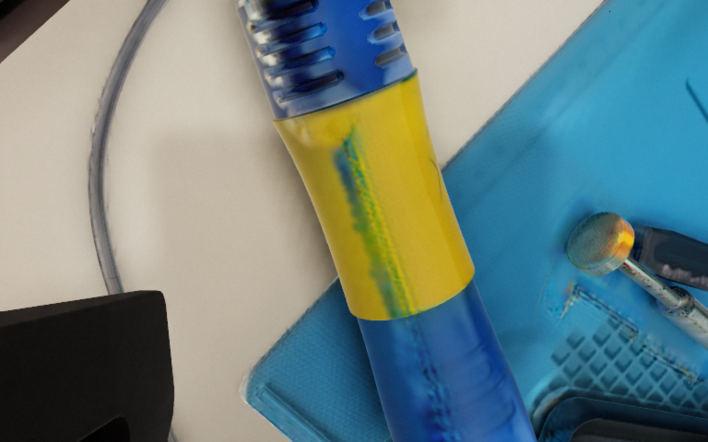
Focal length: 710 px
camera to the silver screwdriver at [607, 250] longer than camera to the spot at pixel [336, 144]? Yes.
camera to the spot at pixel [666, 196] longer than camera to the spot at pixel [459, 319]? Yes.
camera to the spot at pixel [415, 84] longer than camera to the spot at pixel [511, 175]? No.
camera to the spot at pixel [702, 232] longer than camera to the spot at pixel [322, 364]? Yes.
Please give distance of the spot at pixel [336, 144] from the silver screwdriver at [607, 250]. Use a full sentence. The spot at pixel [336, 144] and the silver screwdriver at [607, 250] sit about 10.1 centimetres from each other.
